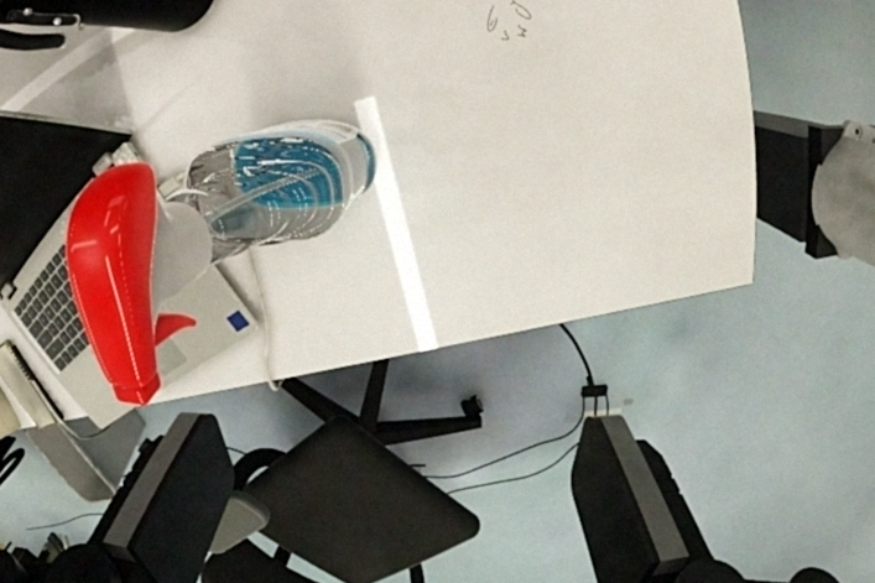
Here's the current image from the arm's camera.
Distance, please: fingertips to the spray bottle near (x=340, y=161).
~201 millimetres

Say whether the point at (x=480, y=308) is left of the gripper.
no

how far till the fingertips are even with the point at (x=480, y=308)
~311 millimetres

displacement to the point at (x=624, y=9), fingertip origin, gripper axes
right 164 millimetres, then up 156 millimetres, then forward 307 millimetres

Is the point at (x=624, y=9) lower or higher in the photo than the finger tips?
higher

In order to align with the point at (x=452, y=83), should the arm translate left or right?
right

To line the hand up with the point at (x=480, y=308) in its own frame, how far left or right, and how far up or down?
right 54 millimetres, then down 121 millimetres

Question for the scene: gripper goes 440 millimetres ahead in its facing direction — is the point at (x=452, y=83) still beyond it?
no

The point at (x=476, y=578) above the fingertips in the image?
no

